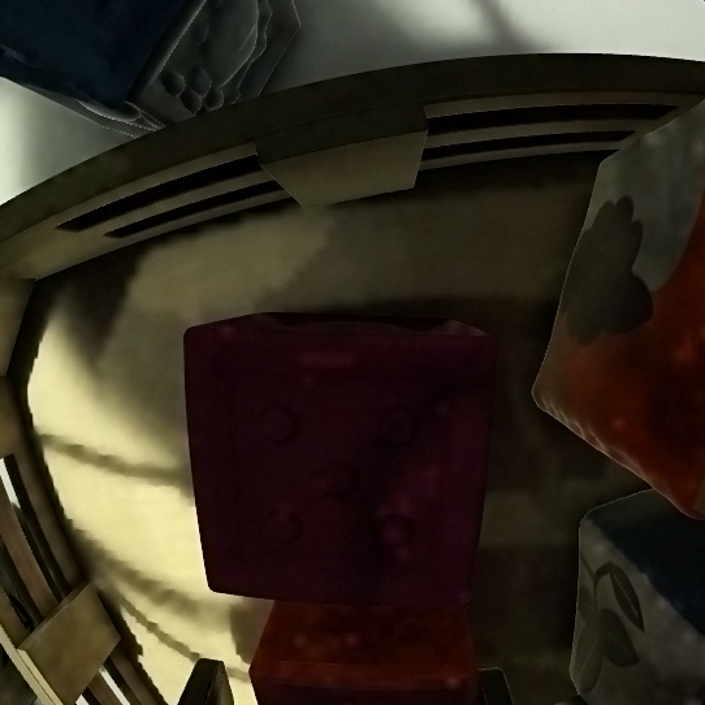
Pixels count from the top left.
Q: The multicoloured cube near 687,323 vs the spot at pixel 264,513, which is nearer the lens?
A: Closer: the multicoloured cube near 687,323
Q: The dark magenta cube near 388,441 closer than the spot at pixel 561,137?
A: yes
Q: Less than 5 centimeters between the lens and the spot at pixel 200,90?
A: no
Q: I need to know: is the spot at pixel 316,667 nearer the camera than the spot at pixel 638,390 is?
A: no
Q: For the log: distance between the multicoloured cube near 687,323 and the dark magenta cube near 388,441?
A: Roughly 5.4 centimeters in a straight line.
